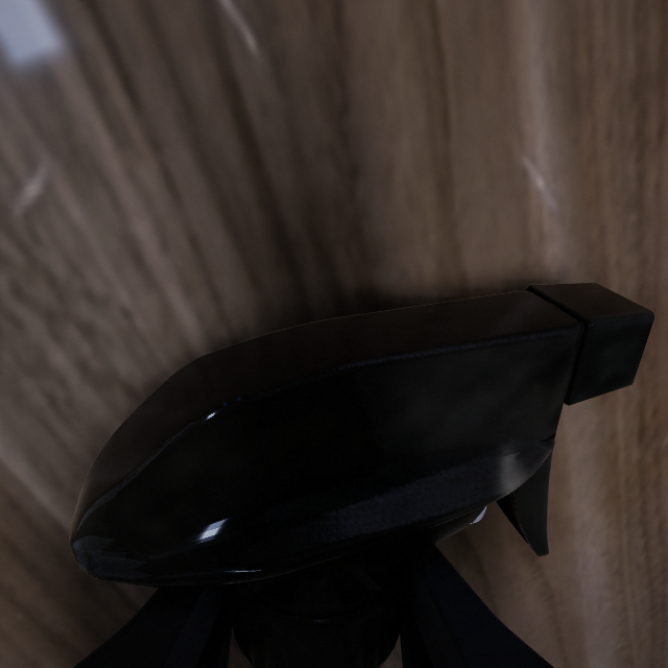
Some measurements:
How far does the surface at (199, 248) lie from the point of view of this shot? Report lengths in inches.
approximately 3.3 inches

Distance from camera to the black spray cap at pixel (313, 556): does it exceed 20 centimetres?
no

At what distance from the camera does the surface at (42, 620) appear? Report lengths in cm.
approximately 10.9 centimetres

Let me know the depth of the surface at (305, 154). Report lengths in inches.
approximately 3.3 inches

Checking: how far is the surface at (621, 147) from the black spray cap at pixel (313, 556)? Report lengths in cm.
approximately 9.2 centimetres

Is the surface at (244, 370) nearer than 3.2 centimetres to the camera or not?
no

